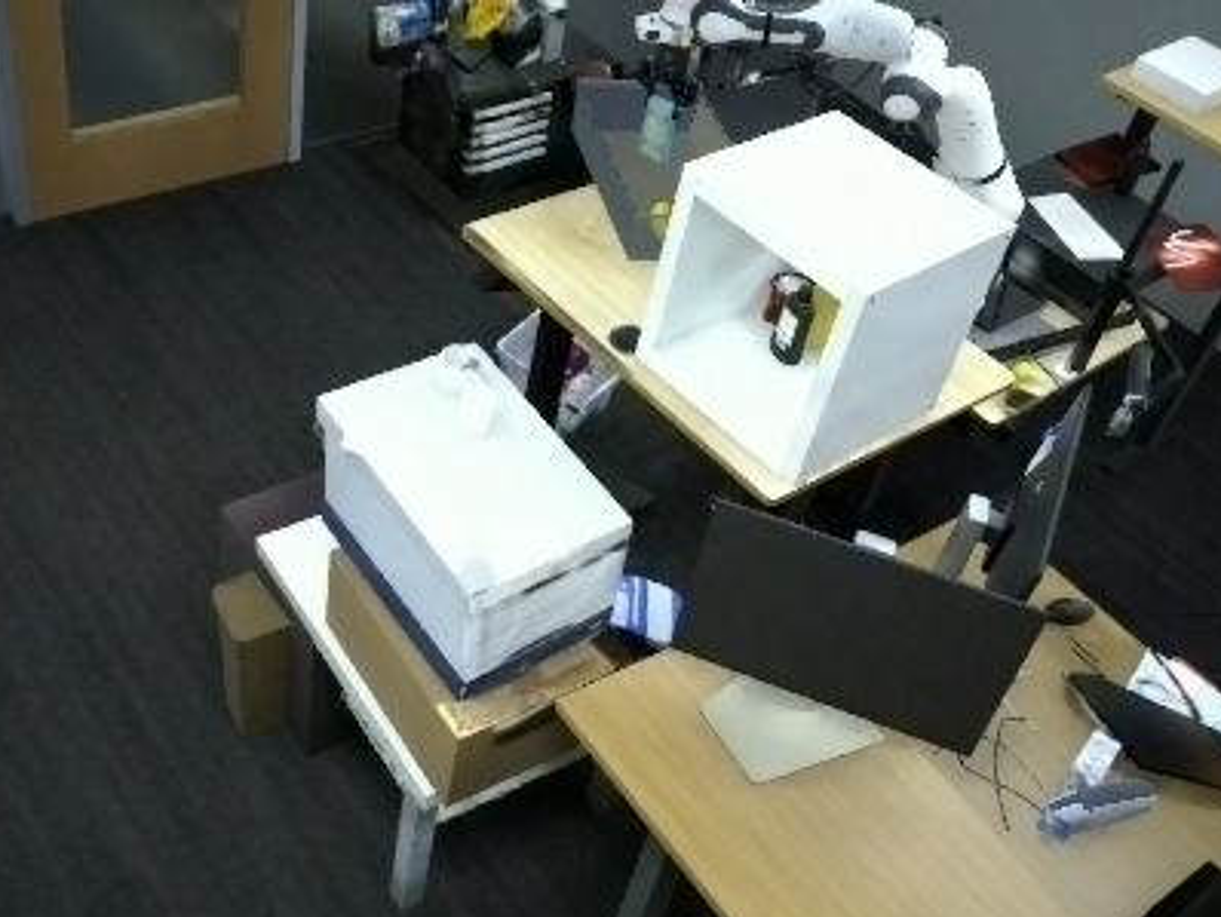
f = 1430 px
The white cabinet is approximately 2.0 feet in width.
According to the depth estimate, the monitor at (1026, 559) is 7.2 feet from the camera.
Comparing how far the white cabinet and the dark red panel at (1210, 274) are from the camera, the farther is the dark red panel.
